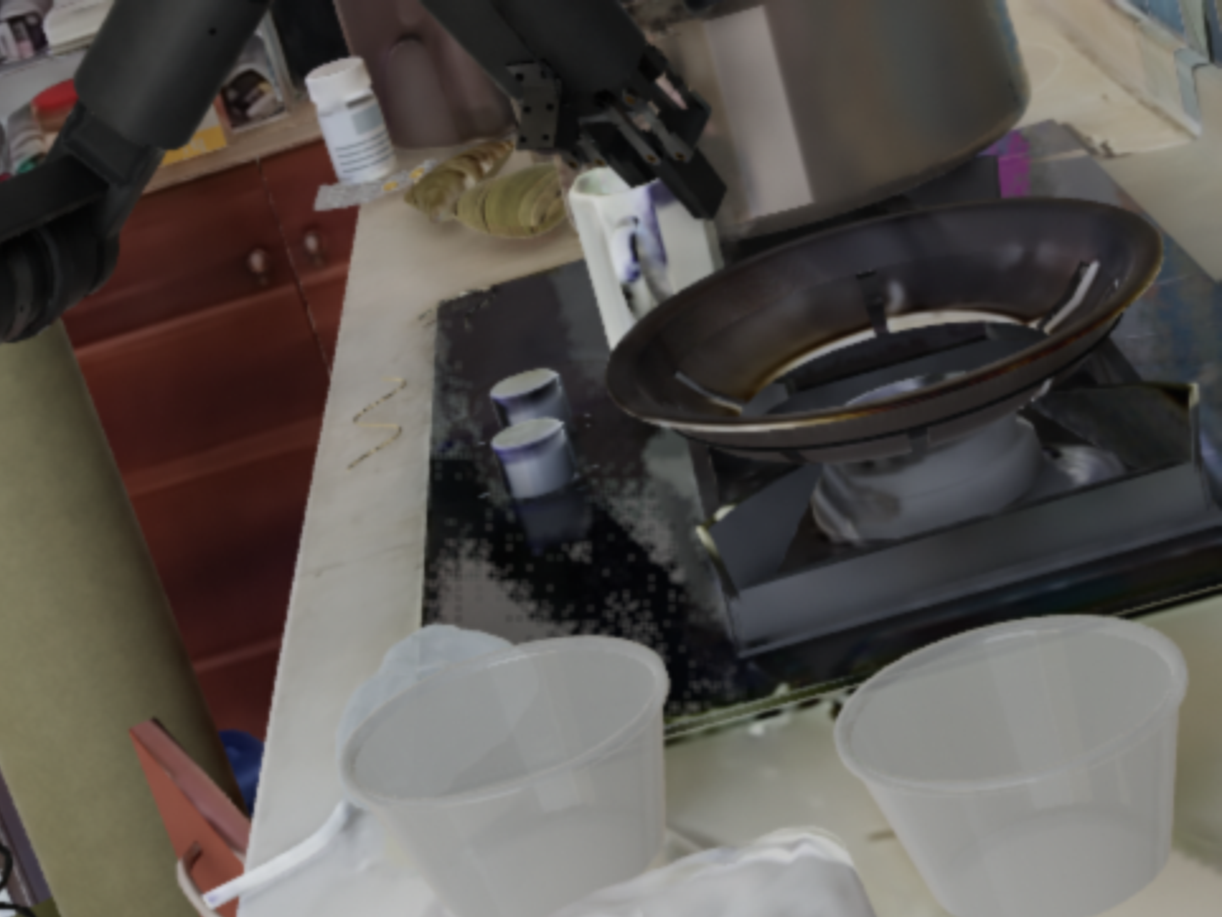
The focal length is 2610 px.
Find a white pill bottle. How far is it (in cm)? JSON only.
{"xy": [354, 163], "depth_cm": 228.9}
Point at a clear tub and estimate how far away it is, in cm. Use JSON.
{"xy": [532, 773], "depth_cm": 96.6}
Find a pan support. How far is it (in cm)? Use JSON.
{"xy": [771, 585], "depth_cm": 113.8}
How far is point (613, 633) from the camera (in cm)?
121.1
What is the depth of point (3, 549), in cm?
177.2
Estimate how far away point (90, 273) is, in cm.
131.7
